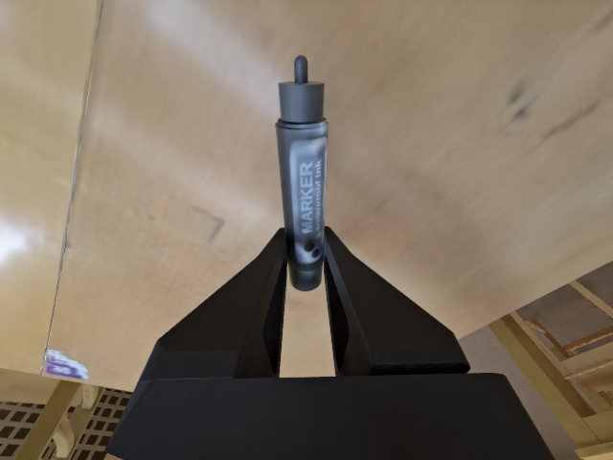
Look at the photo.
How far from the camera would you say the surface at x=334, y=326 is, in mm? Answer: 96 millimeters
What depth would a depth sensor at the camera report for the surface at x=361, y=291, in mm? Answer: 62 millimeters
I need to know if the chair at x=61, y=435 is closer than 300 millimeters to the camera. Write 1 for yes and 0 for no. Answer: 0
